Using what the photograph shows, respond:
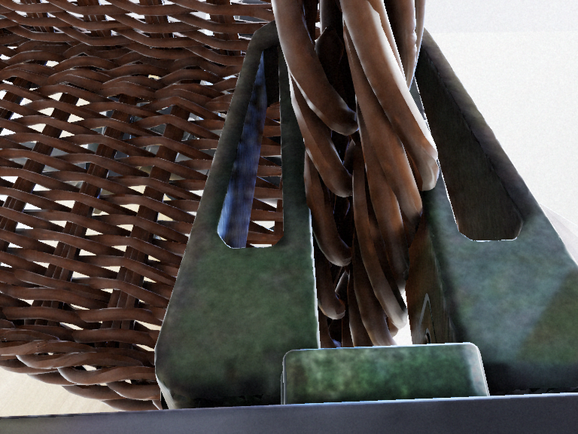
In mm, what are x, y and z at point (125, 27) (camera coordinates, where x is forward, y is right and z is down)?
(199, -48, -55)

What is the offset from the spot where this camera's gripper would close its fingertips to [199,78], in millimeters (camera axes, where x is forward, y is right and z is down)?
(74, -34, -9)

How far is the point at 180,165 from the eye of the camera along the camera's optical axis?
0.18 metres

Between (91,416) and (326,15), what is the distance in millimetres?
46

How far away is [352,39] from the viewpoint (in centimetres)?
6.4

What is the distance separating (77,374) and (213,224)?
8.4cm

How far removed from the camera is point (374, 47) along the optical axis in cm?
6.3

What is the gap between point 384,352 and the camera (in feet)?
0.20

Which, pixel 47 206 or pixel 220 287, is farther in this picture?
pixel 47 206

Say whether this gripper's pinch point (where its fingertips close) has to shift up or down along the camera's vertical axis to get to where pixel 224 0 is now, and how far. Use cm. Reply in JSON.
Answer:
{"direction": "up", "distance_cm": 2.6}

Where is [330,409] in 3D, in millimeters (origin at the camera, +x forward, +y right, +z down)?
(53, 3, 15)

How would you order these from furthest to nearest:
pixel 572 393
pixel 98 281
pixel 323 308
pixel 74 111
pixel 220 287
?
1. pixel 74 111
2. pixel 98 281
3. pixel 323 308
4. pixel 220 287
5. pixel 572 393

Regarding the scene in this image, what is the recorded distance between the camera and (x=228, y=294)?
0.07 metres

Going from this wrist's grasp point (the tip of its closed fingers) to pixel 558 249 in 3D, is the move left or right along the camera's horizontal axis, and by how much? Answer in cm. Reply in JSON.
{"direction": "right", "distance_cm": 2.2}

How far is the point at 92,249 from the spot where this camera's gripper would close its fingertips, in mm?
86

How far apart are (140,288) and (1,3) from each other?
0.11m

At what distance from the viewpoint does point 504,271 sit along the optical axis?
2.97 inches

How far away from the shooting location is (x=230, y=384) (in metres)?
0.07

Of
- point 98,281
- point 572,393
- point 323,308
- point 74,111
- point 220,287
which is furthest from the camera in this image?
point 74,111

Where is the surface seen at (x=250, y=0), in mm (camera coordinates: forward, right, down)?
(430, -25, -137)

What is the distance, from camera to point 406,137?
7.1 cm

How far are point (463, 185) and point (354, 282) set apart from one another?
23 millimetres

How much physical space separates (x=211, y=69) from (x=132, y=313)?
0.248ft

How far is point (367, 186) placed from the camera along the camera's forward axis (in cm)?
8.0

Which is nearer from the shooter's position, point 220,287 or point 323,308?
point 220,287
